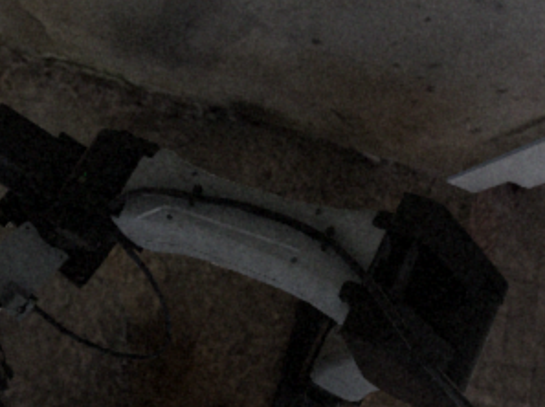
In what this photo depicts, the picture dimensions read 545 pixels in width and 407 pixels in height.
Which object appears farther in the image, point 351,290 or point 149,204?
point 149,204

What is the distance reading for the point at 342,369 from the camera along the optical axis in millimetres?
545

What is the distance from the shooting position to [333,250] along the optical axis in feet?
1.22

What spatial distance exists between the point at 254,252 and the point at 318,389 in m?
0.31

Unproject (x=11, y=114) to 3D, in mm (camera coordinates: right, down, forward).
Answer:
(-196, -67, 480)

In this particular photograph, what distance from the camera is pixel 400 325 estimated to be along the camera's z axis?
332mm

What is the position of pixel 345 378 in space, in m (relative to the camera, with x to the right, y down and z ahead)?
(0.065, 0.156, 0.571)

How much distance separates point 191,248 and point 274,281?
62 millimetres

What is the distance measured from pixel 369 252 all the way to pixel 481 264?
0.256 ft

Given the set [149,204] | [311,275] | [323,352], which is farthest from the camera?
[323,352]

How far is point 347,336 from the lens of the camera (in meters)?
0.35

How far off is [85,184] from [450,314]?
0.26 m

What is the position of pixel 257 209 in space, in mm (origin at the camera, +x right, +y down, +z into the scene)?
(-9, 4, 392)

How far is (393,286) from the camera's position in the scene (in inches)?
14.95

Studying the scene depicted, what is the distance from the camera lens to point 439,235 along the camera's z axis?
1.206ft

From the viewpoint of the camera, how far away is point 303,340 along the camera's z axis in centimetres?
77.4

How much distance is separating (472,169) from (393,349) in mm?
564

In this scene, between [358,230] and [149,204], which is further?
[149,204]

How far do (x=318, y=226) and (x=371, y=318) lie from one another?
0.07m

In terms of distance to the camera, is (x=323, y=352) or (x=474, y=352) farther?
(x=323, y=352)

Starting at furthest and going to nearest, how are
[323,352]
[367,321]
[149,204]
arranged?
[323,352] → [149,204] → [367,321]

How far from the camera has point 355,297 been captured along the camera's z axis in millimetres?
355

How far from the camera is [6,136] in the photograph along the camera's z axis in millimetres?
477
